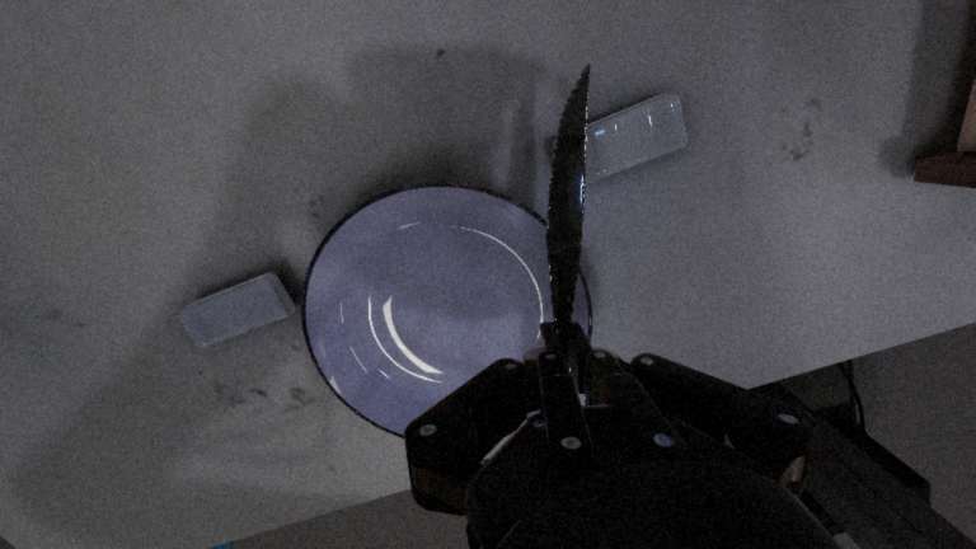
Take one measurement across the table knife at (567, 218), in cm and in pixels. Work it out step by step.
Real span: about 1.7 cm
Opposite edges: (546, 217), (583, 220)
Apparent span = sqrt((583 - 546)^2 + (220 - 217)^2) = 37 px
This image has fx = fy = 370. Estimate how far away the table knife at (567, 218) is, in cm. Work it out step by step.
Distance from the camera = focal length * real span / apparent span = 370 * 1.7 / 37 = 17.0 cm
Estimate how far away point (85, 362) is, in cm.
28.1
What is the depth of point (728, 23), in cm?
20.6
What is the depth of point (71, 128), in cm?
22.5
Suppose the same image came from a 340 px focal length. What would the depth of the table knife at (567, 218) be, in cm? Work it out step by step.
Distance from the camera = focal length * real span / apparent span = 340 * 1.7 / 37 = 15.6 cm
